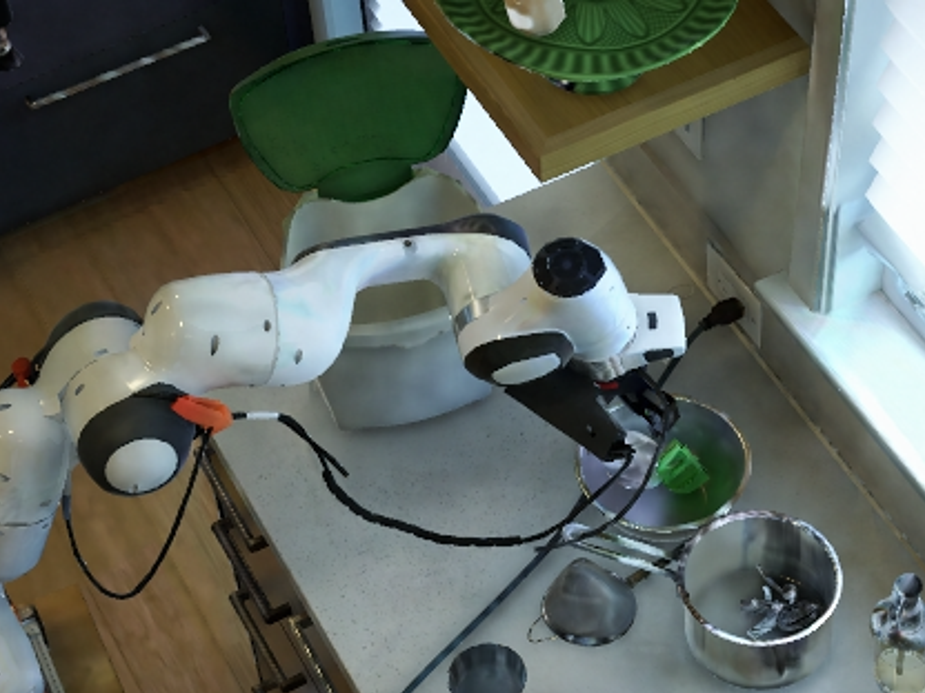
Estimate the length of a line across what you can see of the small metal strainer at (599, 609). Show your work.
True size ≈ 10.3 cm
Opposite edges: (547, 589), (633, 623)
Size in the image = √((633 − 547)² + (623 − 589)²) = 92 px
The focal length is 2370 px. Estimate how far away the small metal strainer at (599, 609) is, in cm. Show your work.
Distance = focal length × true size ÷ size in the image = 2370 × 10.3 ÷ 92 = 265.3 cm
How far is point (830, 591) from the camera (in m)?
2.568
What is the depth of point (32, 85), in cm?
398.8
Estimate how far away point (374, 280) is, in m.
2.378
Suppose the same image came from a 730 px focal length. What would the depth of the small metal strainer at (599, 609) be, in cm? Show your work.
Distance = focal length × true size ÷ size in the image = 730 × 10.3 ÷ 92 = 81.7 cm
